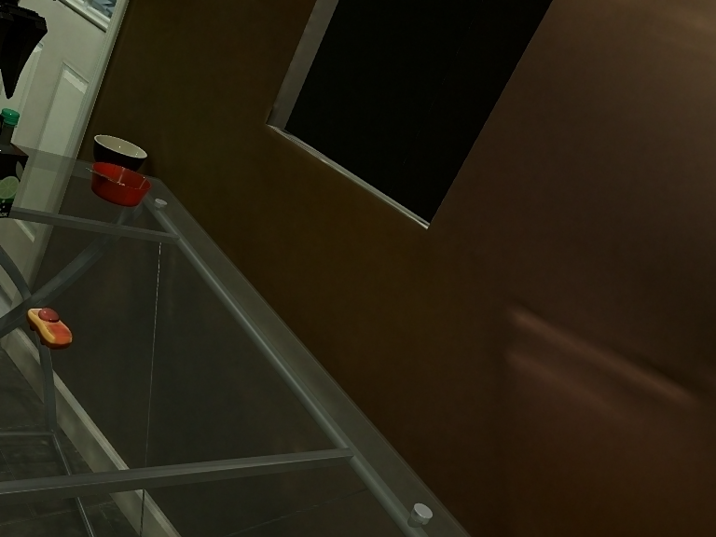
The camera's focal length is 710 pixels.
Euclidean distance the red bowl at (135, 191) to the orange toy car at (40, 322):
0.57 meters
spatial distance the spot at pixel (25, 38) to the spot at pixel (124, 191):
0.37 meters
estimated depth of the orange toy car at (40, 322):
0.88 meters
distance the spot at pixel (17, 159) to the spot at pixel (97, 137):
0.46 meters
